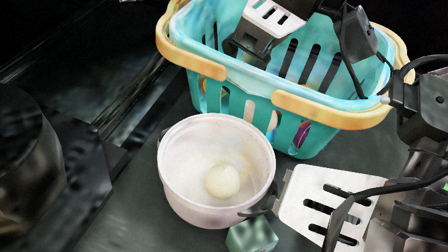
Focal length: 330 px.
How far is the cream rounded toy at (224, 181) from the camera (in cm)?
36.6
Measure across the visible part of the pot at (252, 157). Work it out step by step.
True size ≈ 11.9 cm
Edges: (163, 187), (273, 150)
Apparent size = √((273 - 163)² + (187 - 150)²) = 116 px
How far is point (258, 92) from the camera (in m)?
0.335
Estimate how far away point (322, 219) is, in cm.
23.3
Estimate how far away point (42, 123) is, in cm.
28.1
